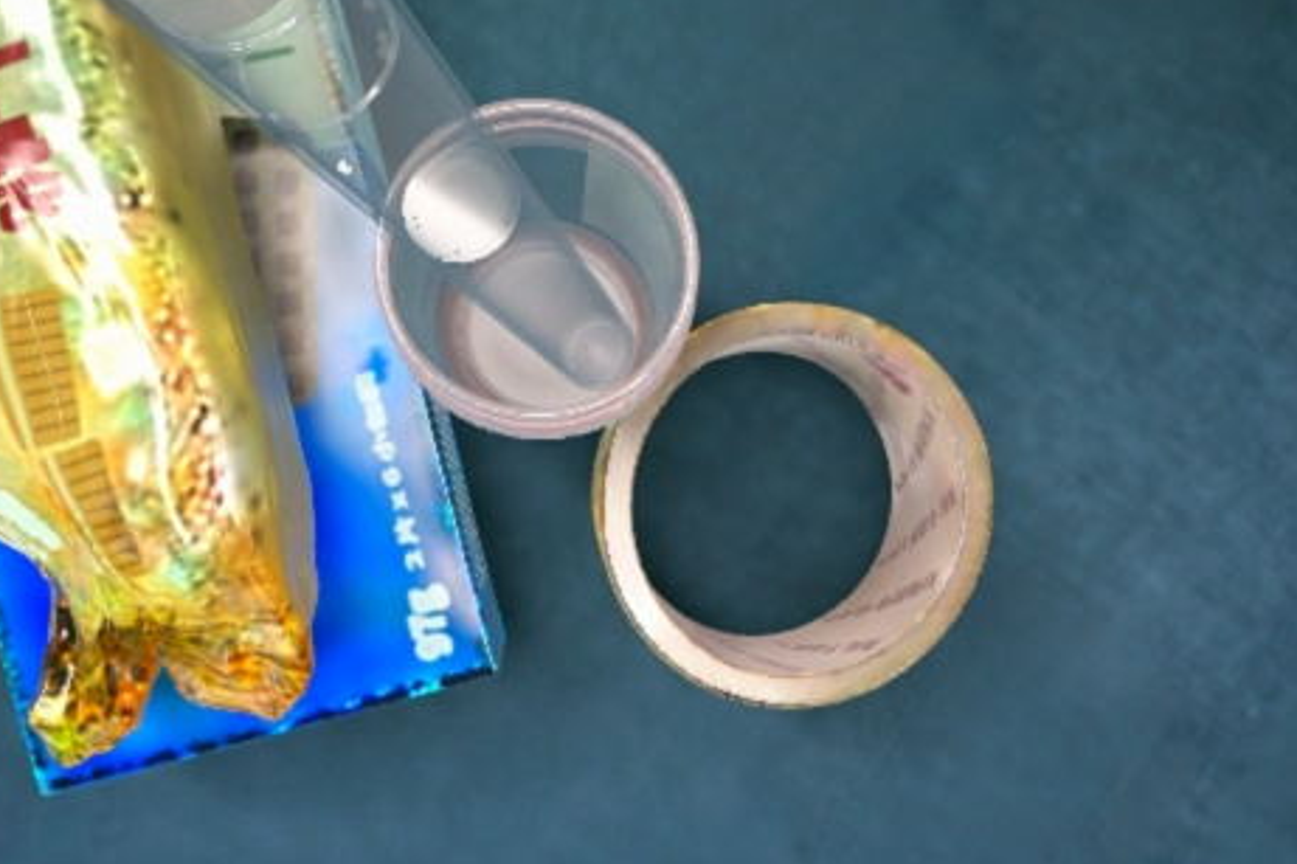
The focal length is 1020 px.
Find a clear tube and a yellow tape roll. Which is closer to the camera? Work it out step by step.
Clear tube: at (440, 159), depth ≈ 12.0 cm
Yellow tape roll: at (898, 586), depth ≈ 25.4 cm
Depths: 12.0 < 25.4
Answer: clear tube
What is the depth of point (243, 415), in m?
0.176
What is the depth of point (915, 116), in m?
0.286
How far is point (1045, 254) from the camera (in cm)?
29.0
